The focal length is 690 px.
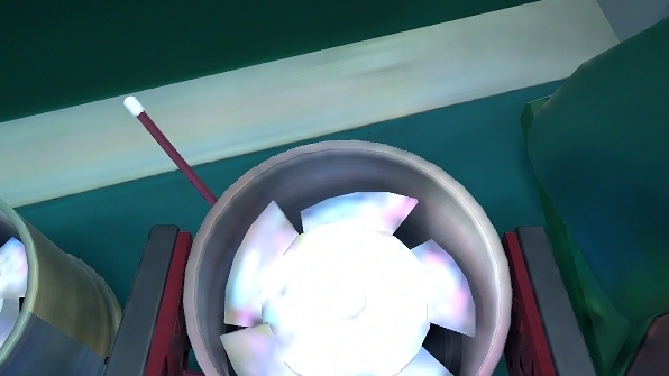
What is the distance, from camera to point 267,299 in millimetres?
129

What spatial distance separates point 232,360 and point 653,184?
0.400 ft

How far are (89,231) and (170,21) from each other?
91 millimetres

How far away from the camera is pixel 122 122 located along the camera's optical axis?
246 mm

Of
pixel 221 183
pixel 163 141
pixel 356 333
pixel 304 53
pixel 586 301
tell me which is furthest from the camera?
pixel 304 53

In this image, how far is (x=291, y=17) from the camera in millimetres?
270

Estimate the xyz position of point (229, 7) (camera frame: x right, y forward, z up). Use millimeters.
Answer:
(-42, 273, 72)

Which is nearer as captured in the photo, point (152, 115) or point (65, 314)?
point (65, 314)

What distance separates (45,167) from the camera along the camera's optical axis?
0.783ft

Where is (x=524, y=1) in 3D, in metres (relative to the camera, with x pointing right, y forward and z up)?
(0.075, 0.273, 0.074)

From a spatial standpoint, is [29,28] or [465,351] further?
[29,28]

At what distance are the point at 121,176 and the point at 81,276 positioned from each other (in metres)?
0.052

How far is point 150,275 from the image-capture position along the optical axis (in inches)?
4.74

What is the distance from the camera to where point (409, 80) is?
25.3 cm

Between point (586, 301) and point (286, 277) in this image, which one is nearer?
point (286, 277)

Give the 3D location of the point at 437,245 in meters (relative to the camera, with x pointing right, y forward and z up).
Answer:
(0.021, 0.142, -0.012)

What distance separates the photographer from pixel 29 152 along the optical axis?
241 mm

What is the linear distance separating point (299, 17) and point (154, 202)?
0.094 metres

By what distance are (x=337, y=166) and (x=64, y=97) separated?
15.8cm

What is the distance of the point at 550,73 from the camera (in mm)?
254

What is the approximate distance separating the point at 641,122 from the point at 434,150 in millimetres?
75

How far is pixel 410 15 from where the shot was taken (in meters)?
0.270

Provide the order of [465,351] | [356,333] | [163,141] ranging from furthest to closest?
[163,141]
[465,351]
[356,333]
